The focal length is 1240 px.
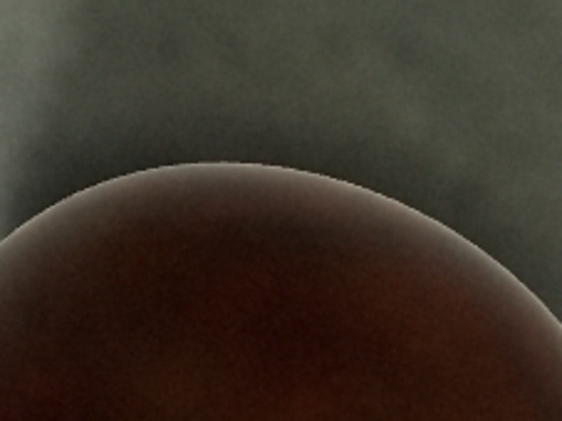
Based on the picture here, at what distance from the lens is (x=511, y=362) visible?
87 mm

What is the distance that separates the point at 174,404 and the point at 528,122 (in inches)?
2.39

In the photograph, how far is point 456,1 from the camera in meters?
0.122

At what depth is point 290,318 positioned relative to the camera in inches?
3.25

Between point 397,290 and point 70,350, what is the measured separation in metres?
0.023

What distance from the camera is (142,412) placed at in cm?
7.8

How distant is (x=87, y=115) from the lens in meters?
0.125

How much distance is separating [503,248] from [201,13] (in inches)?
1.56

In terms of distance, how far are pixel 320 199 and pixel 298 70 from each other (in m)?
0.030

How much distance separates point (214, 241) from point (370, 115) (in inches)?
1.60

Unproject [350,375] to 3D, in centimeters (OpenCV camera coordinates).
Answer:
(0.5, 1.1, 8.0)

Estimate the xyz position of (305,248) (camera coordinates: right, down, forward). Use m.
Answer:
(0.002, 0.003, 0.089)

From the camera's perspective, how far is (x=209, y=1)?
121 mm

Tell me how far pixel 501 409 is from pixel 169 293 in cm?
2.4

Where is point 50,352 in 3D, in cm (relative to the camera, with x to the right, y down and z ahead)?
(-1.6, 1.0, 8.3)

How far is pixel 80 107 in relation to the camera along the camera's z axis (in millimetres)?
124

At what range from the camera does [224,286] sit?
84 millimetres

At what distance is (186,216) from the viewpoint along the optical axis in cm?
9.2
